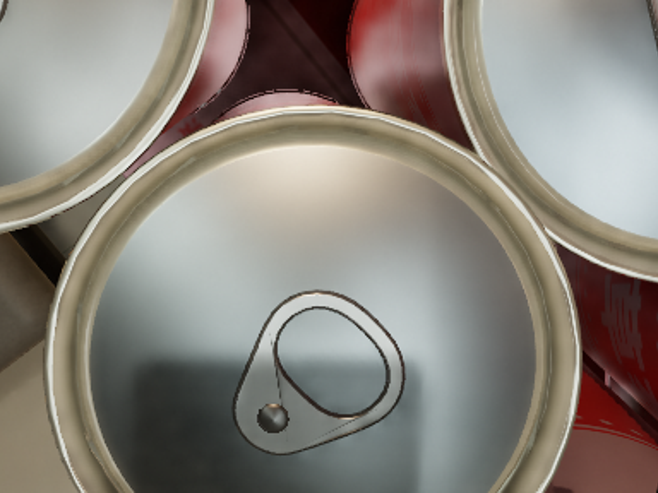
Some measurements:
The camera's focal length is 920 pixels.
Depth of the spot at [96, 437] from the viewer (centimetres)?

14.1 centimetres.

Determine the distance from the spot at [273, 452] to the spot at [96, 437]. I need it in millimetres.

27 millimetres.

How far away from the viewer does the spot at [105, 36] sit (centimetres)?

12.9 centimetres.

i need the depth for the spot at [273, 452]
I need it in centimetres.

13.9 centimetres.

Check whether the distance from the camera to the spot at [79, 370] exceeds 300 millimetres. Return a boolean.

False

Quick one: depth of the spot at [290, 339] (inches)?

5.4 inches.

